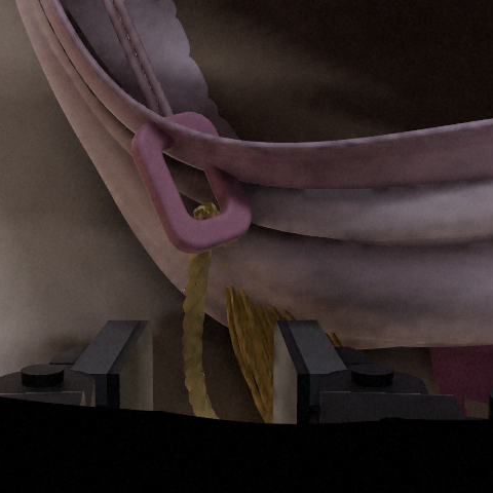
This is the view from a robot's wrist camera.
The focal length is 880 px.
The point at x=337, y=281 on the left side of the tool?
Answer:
No
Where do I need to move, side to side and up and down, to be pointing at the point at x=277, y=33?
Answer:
Right: 1.5 centimeters, up: 6.7 centimeters
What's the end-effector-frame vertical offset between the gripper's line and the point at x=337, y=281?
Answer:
Up: 1.6 centimeters
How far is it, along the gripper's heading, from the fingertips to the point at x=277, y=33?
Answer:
About 9.1 centimeters
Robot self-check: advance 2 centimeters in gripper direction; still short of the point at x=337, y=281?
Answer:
No
